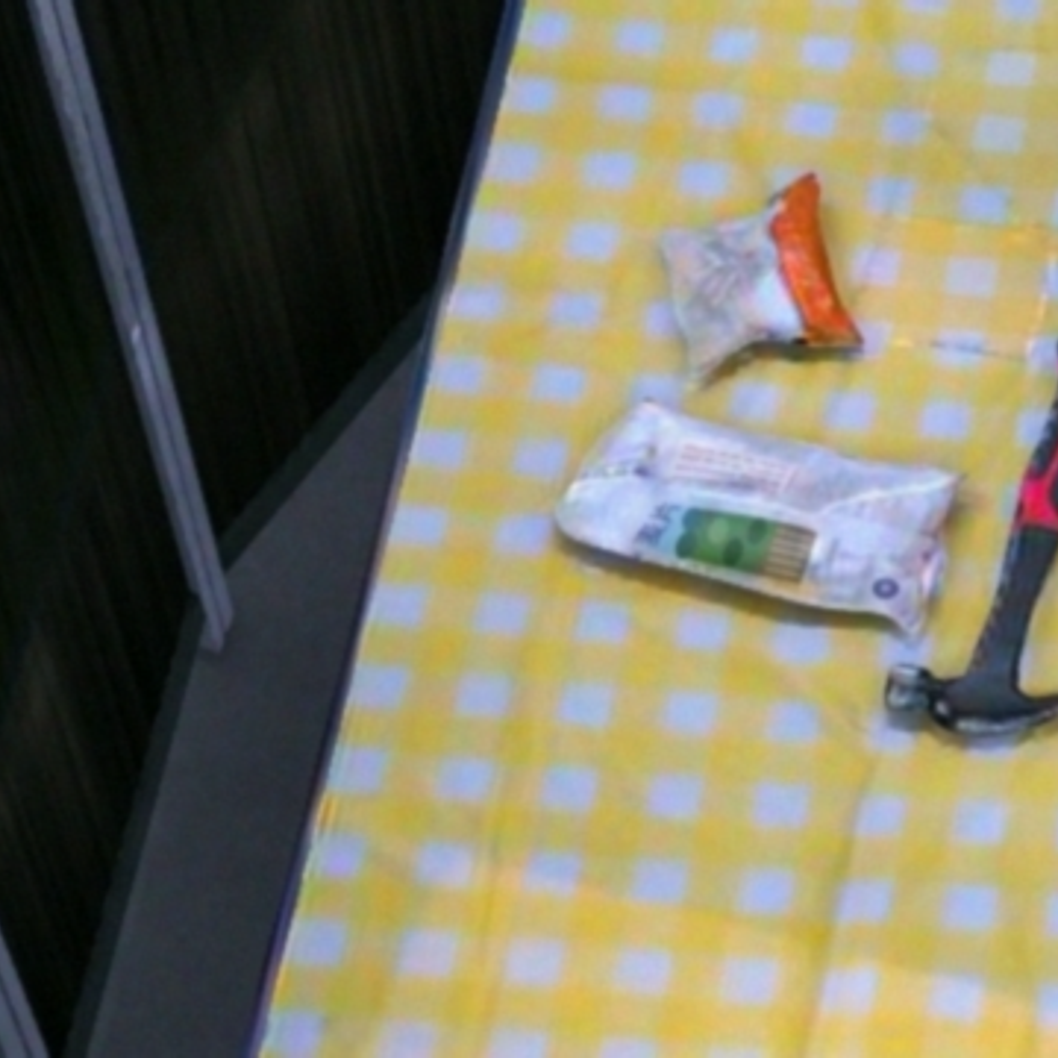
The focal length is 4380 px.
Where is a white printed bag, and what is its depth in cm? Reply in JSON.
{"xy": [827, 506], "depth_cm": 238.8}
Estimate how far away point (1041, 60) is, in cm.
261.4
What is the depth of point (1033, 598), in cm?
235.7
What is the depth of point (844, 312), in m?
2.491
